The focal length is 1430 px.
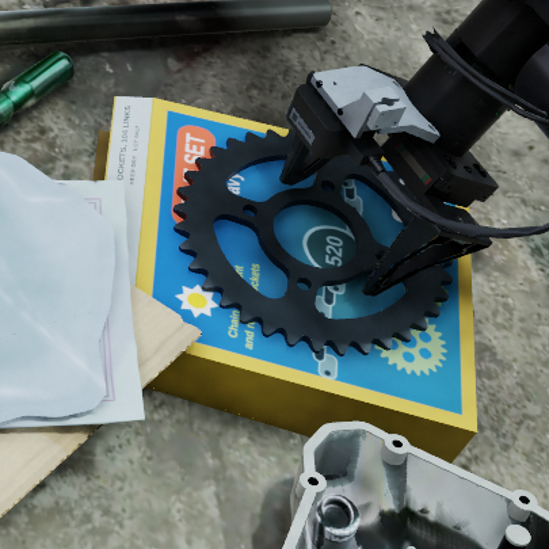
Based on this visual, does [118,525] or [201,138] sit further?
[201,138]

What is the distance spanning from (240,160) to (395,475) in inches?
9.76

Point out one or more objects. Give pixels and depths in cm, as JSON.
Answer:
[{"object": "white sheet", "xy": [18, 273], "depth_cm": 85.3}, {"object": "black sprocket", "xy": [218, 204], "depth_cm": 94.4}]

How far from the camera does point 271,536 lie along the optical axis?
865 mm

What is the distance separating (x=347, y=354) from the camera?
2.958 feet

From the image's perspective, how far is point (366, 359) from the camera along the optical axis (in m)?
0.903

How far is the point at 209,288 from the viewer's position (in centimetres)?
89.9

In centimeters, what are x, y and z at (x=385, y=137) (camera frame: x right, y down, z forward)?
(8.6, -10.6, 111.5)

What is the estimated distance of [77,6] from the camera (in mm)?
1094

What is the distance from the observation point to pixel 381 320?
919 millimetres

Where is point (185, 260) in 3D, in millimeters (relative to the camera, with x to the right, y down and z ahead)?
(-57, -9, 913)

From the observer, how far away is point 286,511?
2.884 ft

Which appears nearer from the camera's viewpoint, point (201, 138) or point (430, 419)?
point (430, 419)

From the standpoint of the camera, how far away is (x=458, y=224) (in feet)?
2.659

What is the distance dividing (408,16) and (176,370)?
468mm

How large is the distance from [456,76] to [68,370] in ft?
0.950

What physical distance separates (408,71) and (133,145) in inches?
11.87
